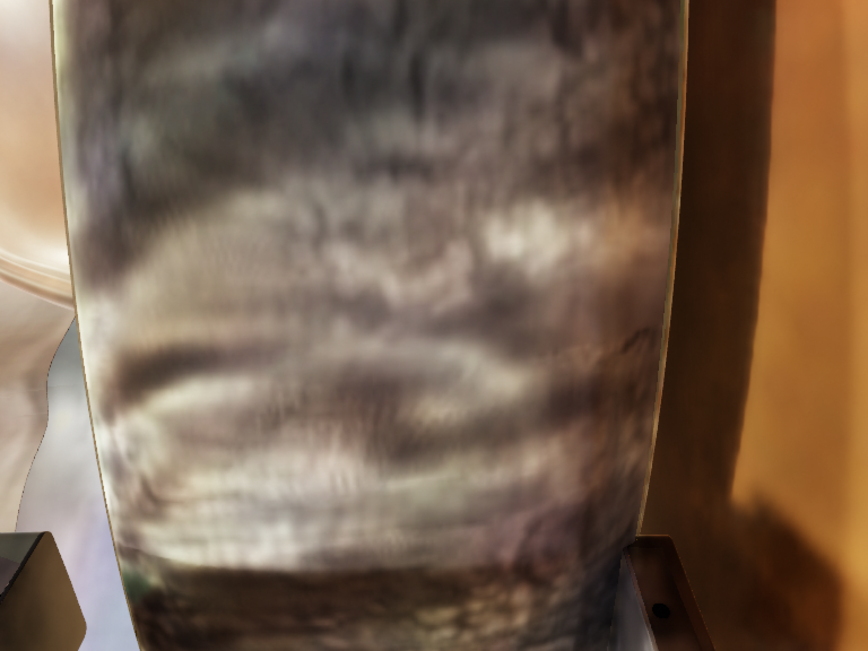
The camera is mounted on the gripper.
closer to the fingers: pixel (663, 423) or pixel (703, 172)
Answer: pixel (663, 423)
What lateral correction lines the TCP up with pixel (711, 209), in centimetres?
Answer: right: 5.0cm
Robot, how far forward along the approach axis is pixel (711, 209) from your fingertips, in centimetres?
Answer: 0.7cm
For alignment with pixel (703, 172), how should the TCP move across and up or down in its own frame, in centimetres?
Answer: right: 4.9cm / up: 5.4cm
